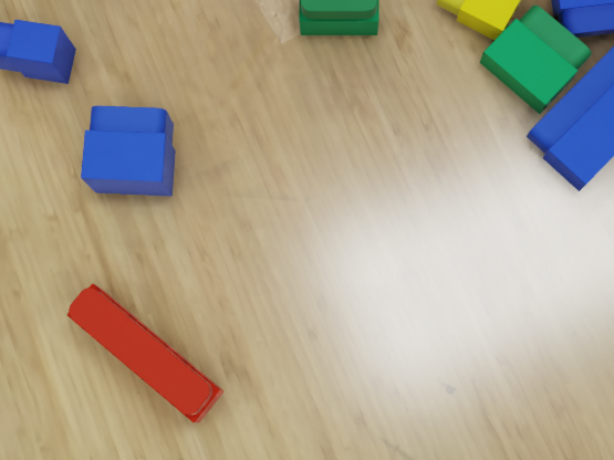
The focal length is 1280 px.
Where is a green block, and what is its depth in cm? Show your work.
Position in the image: (349, 10)
Edges: (300, 6), (379, 6)
Span in pixels = 379 - 300 = 79 px
True span ≈ 6.2 cm
Distance from the camera = focal length × true span / span in pixels = 1280 × 6.2 / 79 = 100.5 cm
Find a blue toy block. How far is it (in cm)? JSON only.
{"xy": [147, 161], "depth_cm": 98.1}
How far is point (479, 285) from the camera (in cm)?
99.4
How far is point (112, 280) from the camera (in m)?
1.025
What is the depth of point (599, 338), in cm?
97.5
